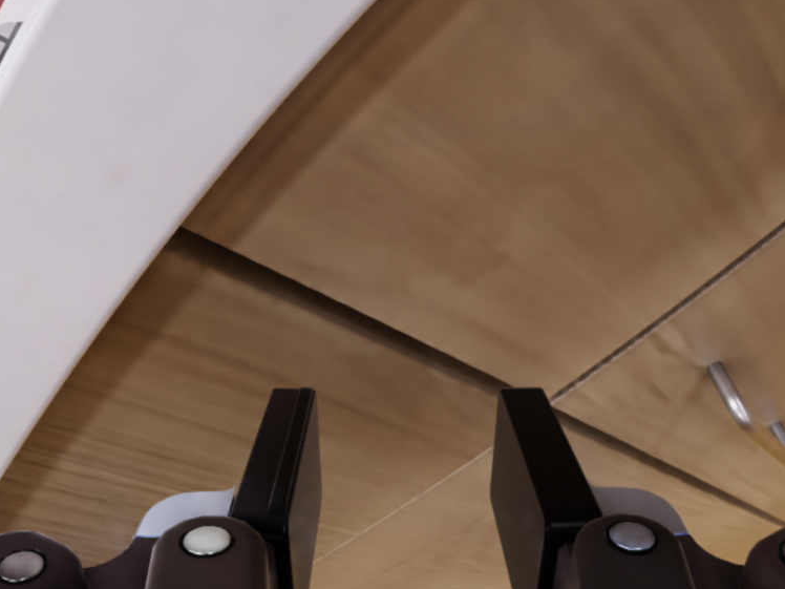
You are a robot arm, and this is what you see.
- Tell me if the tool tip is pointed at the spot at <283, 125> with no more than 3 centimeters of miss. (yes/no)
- no
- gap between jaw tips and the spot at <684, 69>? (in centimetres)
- roughly 10.7 centimeters
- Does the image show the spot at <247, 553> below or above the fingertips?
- below
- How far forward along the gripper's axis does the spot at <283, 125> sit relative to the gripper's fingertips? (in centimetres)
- roughly 4.2 centimeters
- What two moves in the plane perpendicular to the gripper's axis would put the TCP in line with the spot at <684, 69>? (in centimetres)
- right by 6.6 centimeters, then up by 6.4 centimeters
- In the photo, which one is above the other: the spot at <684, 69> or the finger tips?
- the spot at <684, 69>
